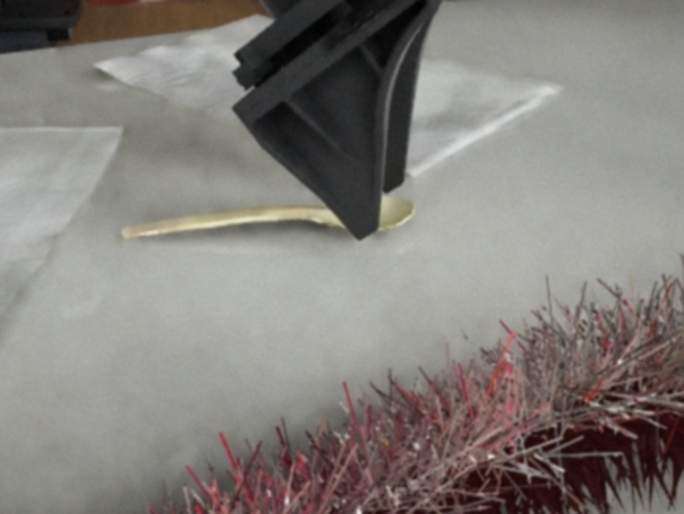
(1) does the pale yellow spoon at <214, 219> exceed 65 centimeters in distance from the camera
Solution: No
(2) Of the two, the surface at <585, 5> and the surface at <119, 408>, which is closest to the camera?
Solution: surface at <119, 408>
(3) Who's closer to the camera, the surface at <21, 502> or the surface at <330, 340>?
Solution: surface at <21, 502>
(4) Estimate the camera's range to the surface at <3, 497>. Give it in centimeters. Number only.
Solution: 30.5
